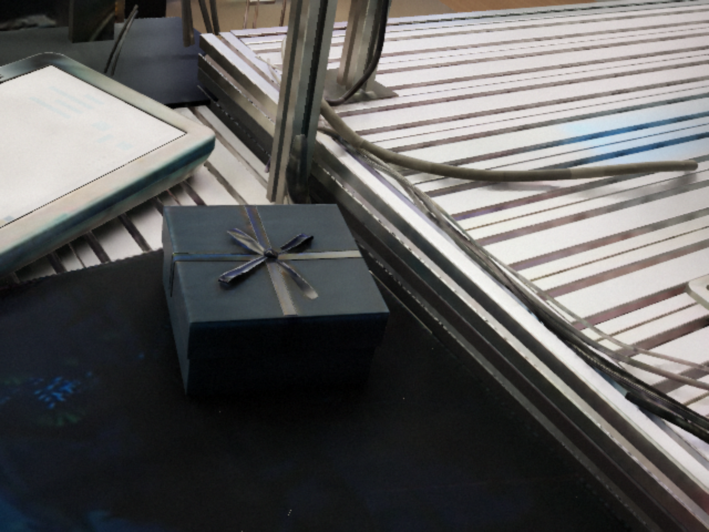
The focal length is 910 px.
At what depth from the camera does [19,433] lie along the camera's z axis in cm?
62.3

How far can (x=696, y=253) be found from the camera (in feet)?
2.753

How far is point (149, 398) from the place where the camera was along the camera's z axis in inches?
26.42

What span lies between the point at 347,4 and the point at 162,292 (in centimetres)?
88.9

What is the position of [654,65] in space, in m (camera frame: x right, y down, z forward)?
(0.407, -0.272, 1.231)

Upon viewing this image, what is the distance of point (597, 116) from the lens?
1.079 m

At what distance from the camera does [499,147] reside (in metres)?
0.945

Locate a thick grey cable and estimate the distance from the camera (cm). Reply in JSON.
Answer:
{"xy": [581, 172], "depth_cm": 89.2}

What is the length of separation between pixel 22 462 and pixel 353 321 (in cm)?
24.9

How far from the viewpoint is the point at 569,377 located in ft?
2.208

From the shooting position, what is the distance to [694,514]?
0.605 metres

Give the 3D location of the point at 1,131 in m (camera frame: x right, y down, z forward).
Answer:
(-0.331, -0.126, 0.849)

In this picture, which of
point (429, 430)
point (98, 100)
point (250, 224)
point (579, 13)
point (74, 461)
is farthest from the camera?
point (579, 13)

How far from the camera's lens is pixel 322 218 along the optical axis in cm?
76.8

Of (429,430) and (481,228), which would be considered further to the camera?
(481,228)

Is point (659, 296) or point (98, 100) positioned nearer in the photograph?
point (659, 296)

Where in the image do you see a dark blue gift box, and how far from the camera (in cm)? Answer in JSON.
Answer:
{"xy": [324, 371], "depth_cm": 70.1}

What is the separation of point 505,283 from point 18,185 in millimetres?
426

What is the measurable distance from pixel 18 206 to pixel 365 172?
309 millimetres
